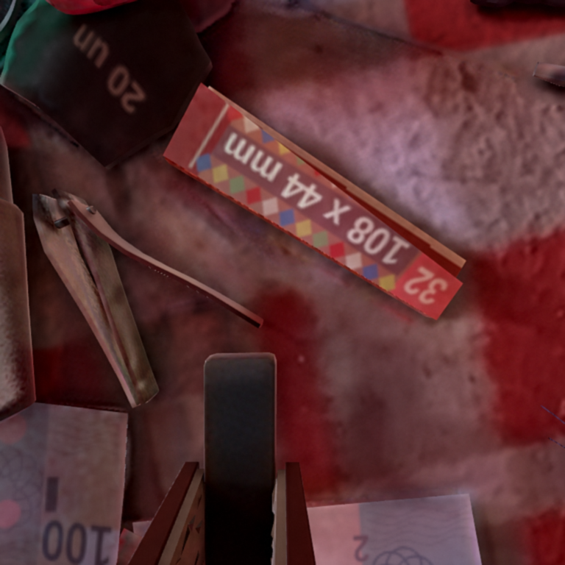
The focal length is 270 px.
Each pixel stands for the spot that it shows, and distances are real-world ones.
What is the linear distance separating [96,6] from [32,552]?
17.2cm

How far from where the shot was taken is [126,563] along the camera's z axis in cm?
9.2

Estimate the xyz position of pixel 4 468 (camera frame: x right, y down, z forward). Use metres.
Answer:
(-0.095, 0.064, 0.091)

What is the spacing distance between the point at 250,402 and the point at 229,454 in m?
0.013

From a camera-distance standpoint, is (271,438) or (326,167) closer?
(271,438)

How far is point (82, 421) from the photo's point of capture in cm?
9.3

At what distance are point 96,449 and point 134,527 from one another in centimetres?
3.2

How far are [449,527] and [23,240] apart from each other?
172 mm

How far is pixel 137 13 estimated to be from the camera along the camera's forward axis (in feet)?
0.258

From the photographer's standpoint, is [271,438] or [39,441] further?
[39,441]

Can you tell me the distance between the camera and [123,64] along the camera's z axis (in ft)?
0.268

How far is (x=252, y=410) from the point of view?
6.2cm

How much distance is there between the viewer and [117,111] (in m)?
0.087

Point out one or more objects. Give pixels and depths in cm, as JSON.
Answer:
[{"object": "small black printed packet", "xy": [59, 64], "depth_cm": 8.1}, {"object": "nail clipper", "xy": [133, 368], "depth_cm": 8.4}, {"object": "red rolling paper pack", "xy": [268, 168], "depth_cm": 8.7}]

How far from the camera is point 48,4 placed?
0.283 feet

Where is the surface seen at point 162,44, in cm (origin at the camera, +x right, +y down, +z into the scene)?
(-3.7, -7.3, 8.3)

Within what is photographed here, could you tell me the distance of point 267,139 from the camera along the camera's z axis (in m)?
0.085
